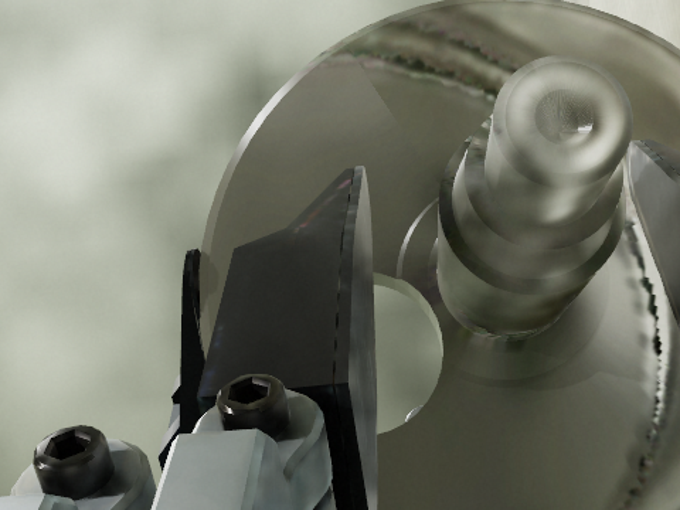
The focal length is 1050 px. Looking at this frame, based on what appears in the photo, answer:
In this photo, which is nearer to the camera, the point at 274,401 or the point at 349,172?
the point at 274,401

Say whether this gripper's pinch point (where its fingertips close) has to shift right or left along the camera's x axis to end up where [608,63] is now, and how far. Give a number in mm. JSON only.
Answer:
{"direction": "right", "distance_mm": 23}

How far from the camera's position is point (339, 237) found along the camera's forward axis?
0.352 ft

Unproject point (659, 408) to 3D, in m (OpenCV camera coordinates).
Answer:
(0.049, 0.024, 0.159)

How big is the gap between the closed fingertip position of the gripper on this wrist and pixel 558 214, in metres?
0.043

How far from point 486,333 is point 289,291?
60 millimetres

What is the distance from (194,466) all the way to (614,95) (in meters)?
0.048

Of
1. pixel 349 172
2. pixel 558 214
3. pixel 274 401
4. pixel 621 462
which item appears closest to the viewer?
pixel 274 401

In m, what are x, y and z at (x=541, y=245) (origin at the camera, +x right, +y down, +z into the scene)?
(0.020, -0.001, 0.103)

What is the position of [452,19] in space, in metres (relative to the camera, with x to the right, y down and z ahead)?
(0.019, -0.039, 0.174)

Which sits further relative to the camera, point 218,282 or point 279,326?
point 218,282

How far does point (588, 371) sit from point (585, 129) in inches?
3.14

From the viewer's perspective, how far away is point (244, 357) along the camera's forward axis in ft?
0.295

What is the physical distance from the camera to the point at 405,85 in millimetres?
173

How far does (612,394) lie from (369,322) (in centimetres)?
6.0

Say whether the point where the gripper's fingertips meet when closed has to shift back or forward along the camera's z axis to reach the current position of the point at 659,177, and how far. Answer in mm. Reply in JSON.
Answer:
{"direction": "back", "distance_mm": 20}

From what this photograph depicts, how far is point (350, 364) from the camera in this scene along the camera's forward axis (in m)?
0.088

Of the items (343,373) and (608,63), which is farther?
(608,63)

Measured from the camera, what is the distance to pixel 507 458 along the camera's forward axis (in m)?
0.160

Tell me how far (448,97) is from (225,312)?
0.086 meters

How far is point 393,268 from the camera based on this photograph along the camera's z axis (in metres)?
0.167

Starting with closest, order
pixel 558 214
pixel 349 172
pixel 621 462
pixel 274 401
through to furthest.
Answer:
pixel 274 401, pixel 558 214, pixel 349 172, pixel 621 462

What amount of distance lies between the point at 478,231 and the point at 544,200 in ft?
0.053

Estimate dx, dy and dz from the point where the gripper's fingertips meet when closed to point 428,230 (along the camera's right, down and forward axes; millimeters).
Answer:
(-7, 7, 24)

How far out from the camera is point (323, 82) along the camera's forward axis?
6.82 inches

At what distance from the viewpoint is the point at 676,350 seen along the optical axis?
16.1cm

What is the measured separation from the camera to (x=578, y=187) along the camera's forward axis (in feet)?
0.291
